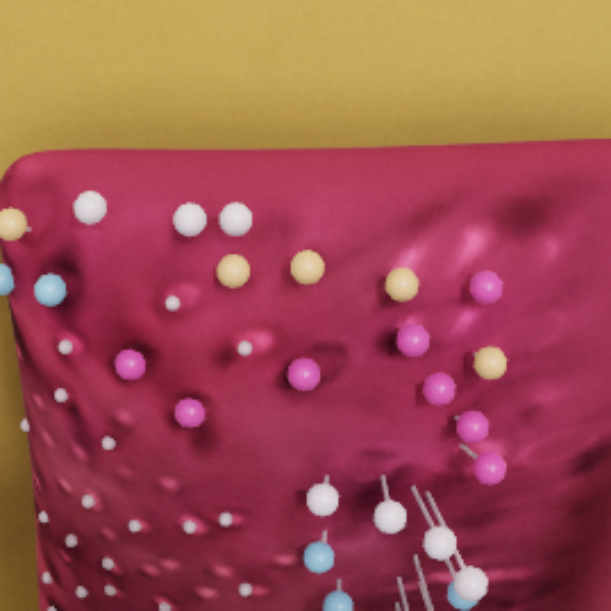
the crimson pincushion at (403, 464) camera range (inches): 6.1
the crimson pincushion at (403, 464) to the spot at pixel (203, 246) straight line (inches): 1.4
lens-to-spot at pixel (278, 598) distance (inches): 6.6
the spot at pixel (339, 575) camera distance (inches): 6.5
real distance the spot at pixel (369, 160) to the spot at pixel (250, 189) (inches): 0.6
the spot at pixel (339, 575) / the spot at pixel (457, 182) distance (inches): 2.0
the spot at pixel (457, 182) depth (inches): 6.0
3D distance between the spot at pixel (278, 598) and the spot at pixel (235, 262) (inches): 1.9
